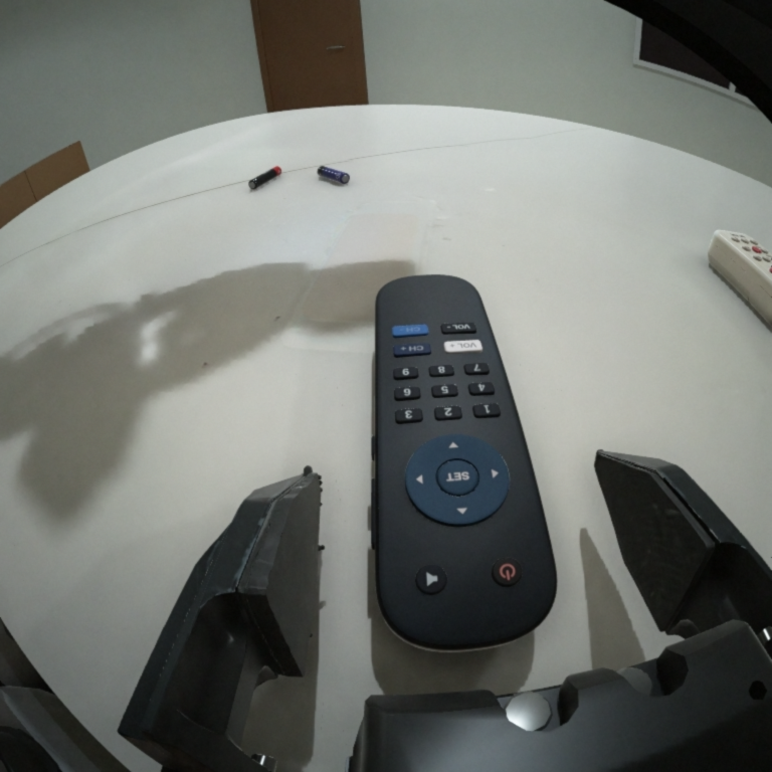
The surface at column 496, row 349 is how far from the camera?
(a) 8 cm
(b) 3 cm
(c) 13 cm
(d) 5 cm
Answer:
(c) 13 cm
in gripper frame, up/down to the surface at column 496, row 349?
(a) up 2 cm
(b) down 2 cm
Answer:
(a) up 2 cm
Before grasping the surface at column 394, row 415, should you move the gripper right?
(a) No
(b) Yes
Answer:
(a) No
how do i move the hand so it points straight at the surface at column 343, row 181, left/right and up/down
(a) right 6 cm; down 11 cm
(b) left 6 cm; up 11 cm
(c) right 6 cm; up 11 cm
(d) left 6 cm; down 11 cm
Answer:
(b) left 6 cm; up 11 cm
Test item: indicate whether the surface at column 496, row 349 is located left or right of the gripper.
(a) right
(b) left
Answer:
(a) right
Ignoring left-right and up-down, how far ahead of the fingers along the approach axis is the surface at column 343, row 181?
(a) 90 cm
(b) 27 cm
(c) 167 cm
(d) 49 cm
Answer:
(b) 27 cm
